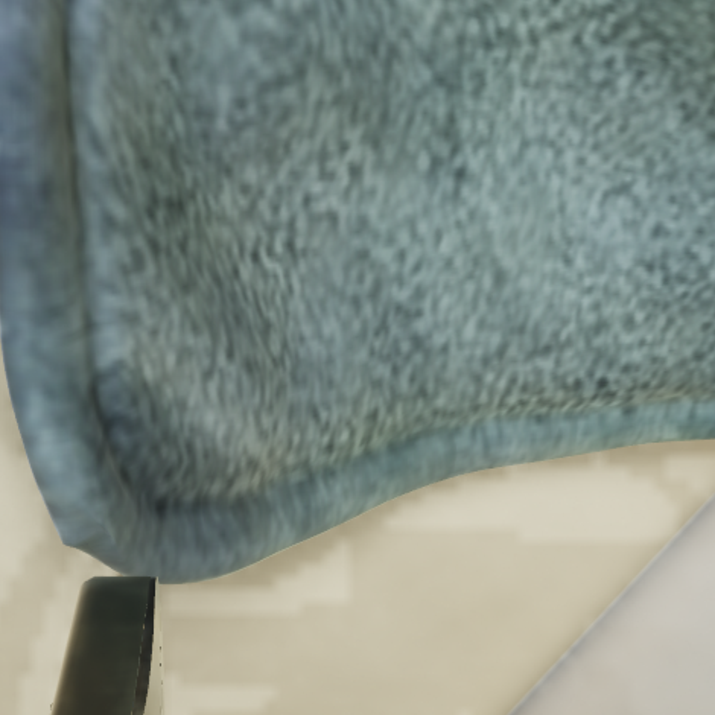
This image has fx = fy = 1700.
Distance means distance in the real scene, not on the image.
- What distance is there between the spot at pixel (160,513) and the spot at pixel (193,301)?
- distance from the spot at pixel (160,513) to the spot at pixel (193,301) is roughly 2.7 cm
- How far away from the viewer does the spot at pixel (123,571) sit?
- From the lens, the spot at pixel (123,571) is about 20.5 cm away.
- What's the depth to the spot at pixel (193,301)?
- In camera coordinates, the spot at pixel (193,301) has a depth of 20.1 cm.
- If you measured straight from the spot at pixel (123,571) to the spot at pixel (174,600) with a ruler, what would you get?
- The direct distance between the spot at pixel (123,571) and the spot at pixel (174,600) works out to 4.5 cm.
